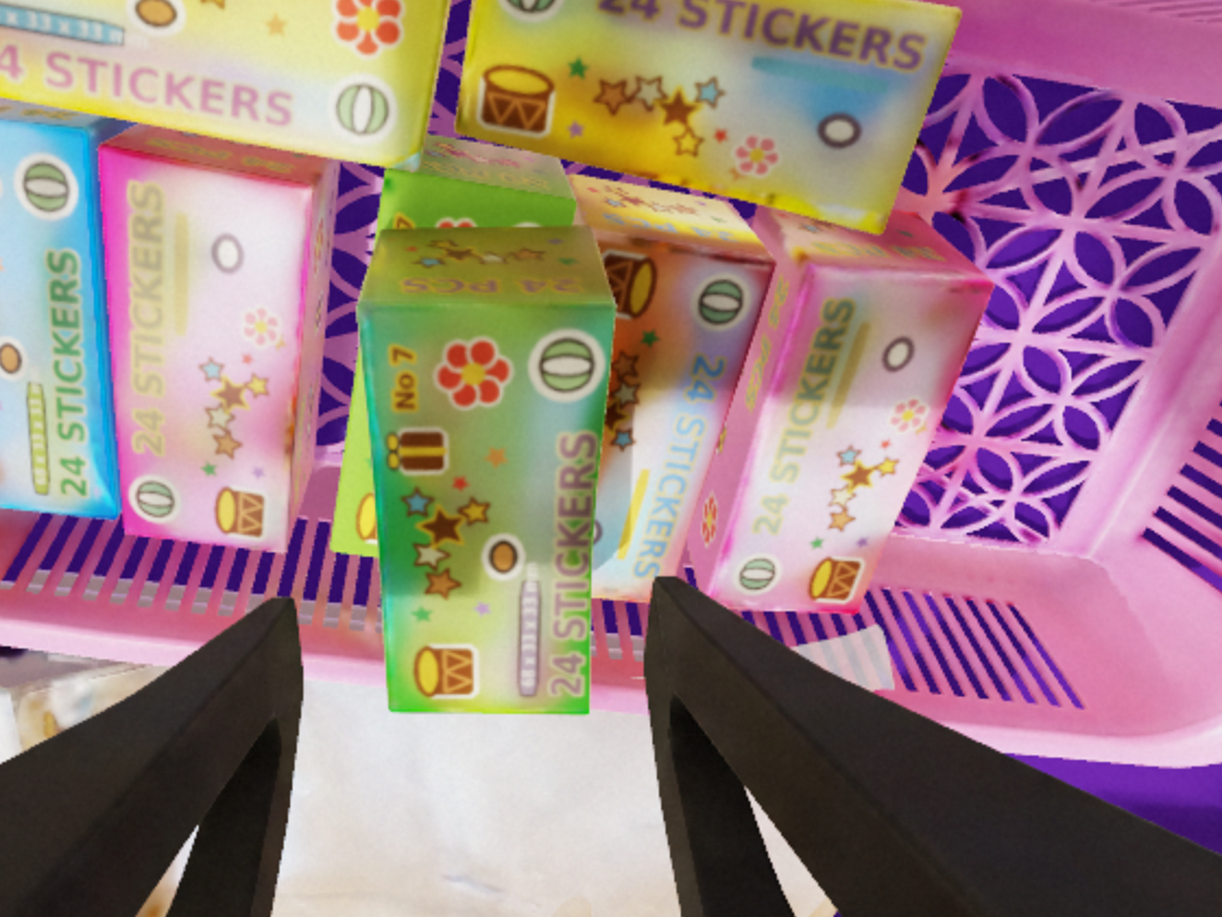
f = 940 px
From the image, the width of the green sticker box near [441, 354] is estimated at three centimetres.
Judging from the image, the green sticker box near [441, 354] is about seven centimetres long.
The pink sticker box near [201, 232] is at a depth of fourteen centimetres.
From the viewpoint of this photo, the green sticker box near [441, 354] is eleven centimetres away.
